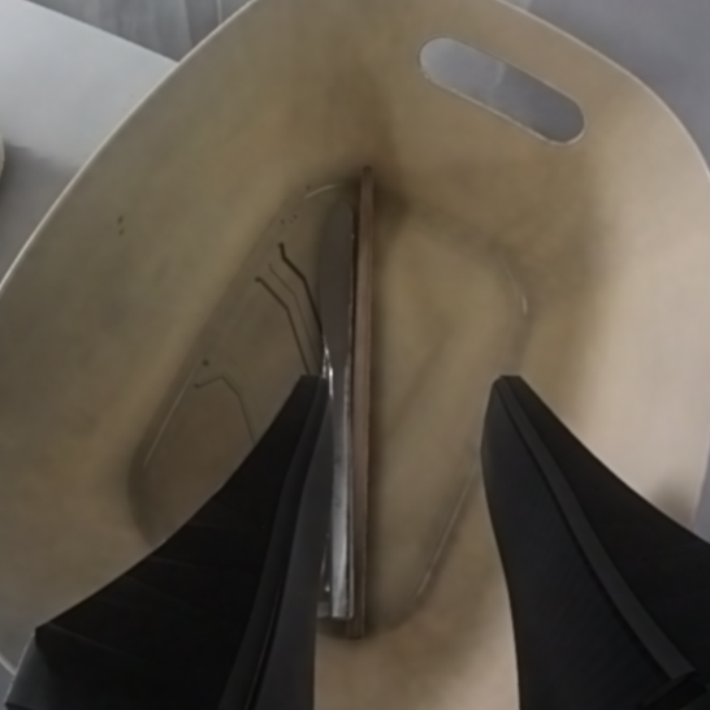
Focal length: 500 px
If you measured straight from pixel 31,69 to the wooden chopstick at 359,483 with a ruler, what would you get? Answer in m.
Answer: About 0.353 meters
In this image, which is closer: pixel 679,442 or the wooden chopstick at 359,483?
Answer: Pixel 679,442
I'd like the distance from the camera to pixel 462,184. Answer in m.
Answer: About 0.241 meters
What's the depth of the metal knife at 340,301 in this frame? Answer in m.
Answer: About 0.247 meters
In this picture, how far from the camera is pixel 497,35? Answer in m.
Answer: About 0.158 meters
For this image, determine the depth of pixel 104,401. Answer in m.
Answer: About 0.163 meters
